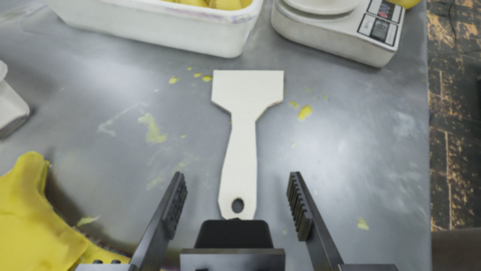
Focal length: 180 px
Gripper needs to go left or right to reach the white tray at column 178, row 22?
Left
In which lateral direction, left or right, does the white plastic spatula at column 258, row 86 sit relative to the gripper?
Right
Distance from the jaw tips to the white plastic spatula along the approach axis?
162 millimetres
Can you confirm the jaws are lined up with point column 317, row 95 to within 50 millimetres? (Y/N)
N
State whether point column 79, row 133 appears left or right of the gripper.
Left
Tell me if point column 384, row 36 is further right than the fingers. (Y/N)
Y
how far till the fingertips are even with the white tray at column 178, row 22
215 millimetres
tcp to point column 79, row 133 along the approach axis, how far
95 millimetres
